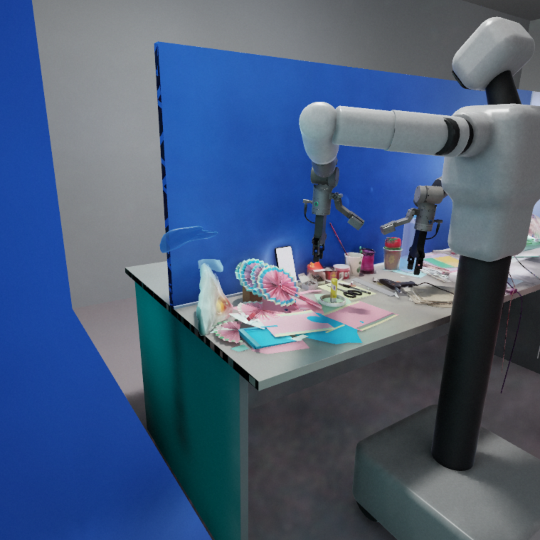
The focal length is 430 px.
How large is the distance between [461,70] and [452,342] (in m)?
0.74

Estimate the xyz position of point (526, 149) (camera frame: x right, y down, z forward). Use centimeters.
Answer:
(59.2, -28.0, 100.4)

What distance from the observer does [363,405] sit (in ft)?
6.93

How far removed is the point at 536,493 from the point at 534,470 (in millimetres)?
102

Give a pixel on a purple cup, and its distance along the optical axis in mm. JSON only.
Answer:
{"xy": [366, 265], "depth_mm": 1737}

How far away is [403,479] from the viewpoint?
4.307 feet

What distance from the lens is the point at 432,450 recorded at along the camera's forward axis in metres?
1.41

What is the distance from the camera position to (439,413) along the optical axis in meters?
1.36

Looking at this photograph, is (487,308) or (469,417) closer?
(487,308)

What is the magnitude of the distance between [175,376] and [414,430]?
86.0 cm

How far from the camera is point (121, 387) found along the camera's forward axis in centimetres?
223.8

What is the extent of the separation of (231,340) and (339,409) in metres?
1.15

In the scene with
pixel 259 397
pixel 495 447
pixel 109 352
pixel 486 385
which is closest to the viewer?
pixel 486 385

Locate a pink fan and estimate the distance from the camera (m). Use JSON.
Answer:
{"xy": [233, 327], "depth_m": 1.207}

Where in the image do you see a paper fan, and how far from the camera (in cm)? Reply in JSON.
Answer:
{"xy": [277, 288], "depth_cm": 135.9}

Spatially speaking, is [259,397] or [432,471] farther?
[259,397]

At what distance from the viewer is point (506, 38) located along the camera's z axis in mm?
1009

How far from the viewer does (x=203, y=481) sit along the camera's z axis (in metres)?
1.40

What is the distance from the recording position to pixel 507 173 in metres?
1.01

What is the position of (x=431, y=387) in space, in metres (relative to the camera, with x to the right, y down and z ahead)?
(0.848, 0.617, 2.278)

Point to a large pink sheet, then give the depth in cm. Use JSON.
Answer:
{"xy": [302, 324], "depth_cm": 126.3}
